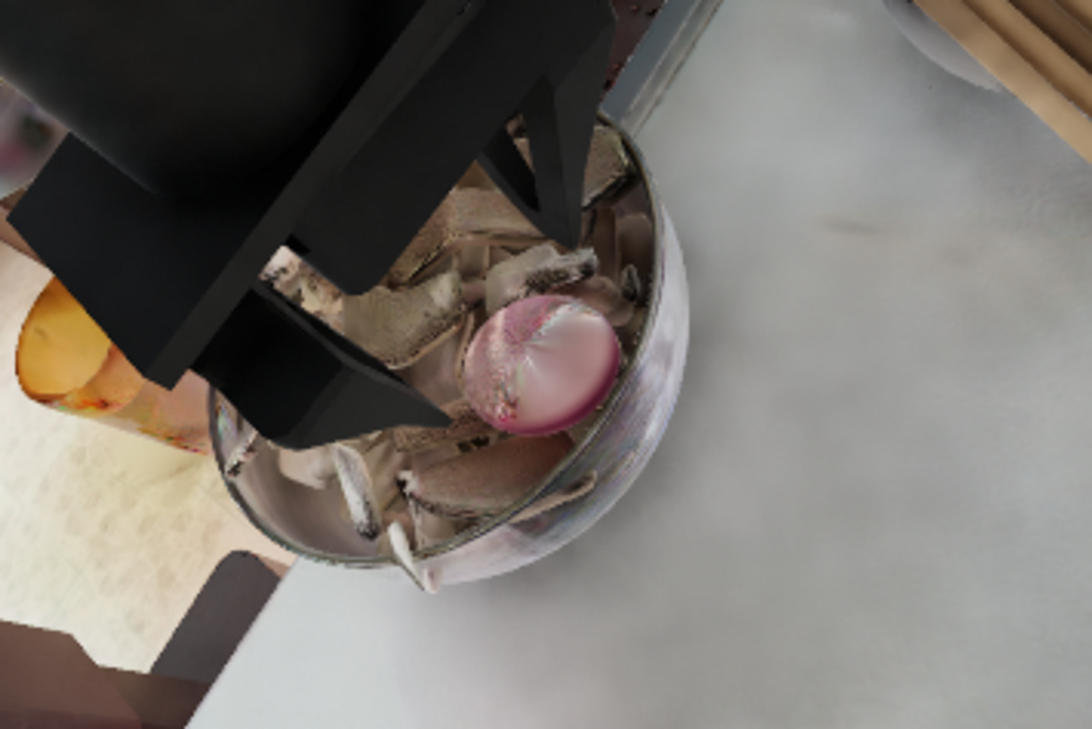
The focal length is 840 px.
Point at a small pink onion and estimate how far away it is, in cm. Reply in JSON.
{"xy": [555, 373], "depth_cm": 23.2}
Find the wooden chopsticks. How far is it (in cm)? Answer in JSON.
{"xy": [1084, 136], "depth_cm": 19.4}
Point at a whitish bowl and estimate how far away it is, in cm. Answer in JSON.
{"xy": [644, 426], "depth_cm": 25.2}
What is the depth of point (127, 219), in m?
0.145
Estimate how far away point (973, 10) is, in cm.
21.9
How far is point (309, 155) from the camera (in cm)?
12.7
